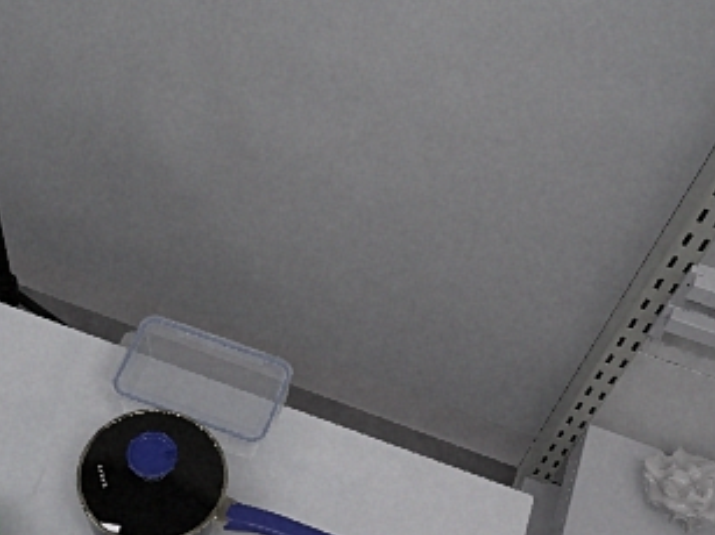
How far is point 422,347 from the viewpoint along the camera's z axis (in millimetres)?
1970

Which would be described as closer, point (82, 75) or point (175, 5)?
point (175, 5)

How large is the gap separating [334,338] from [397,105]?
0.615 meters

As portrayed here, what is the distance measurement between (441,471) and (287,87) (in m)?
0.608

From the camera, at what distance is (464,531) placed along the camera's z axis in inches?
49.91

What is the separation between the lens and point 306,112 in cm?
161.2

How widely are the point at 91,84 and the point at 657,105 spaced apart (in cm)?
85.2

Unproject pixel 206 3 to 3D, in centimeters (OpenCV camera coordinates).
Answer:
(-20.9, -36.4, 151.1)

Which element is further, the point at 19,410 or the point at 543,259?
the point at 543,259

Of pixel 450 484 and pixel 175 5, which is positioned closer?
pixel 450 484

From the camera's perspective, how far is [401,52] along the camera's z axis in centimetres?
147.1

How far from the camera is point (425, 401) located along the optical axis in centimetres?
210.1

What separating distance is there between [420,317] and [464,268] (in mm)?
172

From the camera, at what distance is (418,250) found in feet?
5.802

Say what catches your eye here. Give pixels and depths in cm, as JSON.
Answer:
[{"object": "cookware", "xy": [126, 459], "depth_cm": 115.7}]

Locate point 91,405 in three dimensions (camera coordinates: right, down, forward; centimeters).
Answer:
(-31.9, 16.6, 129.0)

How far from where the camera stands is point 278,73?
5.147ft

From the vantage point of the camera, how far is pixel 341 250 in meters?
1.830
